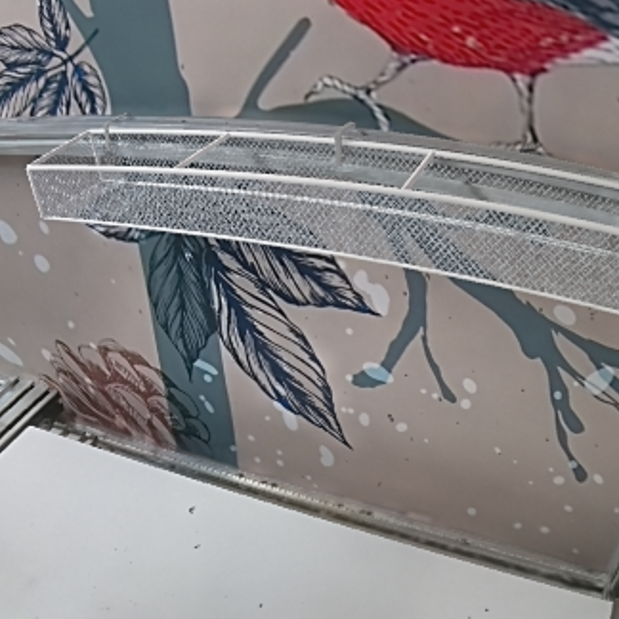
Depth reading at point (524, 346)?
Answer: About 521 mm.
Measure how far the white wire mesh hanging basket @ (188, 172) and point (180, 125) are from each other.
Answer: About 102 mm.
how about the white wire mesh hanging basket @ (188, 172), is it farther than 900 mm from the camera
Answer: No.
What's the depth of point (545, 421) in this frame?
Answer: About 545 mm.
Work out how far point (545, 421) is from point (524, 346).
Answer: About 77 mm.
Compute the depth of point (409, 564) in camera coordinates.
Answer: About 565 mm.
